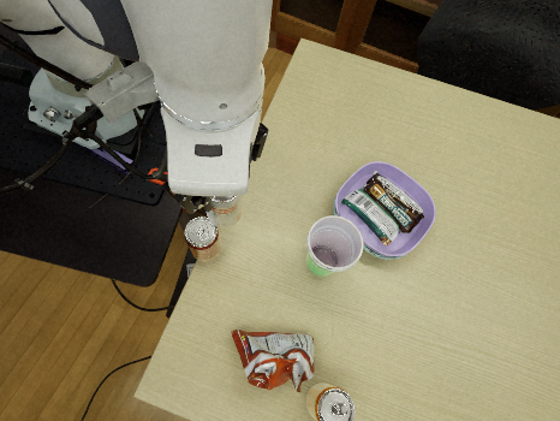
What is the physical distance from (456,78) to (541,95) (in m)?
0.257

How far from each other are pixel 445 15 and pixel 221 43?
1.058 meters

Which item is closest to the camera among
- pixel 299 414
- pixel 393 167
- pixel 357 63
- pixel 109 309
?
pixel 299 414

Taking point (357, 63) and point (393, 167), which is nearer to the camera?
point (393, 167)

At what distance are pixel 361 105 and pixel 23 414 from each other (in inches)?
56.88

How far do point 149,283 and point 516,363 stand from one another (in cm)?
68.6

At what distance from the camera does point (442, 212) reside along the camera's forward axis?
2.458 feet

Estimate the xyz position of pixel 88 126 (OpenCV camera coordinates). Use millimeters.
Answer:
(-178, -77, 313)

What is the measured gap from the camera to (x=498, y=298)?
0.683 meters

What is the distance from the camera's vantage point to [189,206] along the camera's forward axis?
1.290 ft

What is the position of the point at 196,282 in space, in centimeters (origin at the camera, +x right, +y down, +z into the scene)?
(-15.9, 13.5, 64.4)

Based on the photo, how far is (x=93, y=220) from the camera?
639mm

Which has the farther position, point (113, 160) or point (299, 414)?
point (113, 160)

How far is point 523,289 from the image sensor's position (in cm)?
69.5

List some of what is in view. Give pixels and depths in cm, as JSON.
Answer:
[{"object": "red candy bag", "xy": [266, 363], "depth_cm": 51.5}, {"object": "cup", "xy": [338, 248], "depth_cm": 65.1}, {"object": "orange soda can", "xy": [328, 410], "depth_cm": 48.8}, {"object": "green snack bar", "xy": [363, 211], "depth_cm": 68.0}]

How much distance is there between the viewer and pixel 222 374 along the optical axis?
58.6 centimetres

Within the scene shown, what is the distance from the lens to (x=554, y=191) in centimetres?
79.6

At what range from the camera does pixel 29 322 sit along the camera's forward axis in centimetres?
123.9
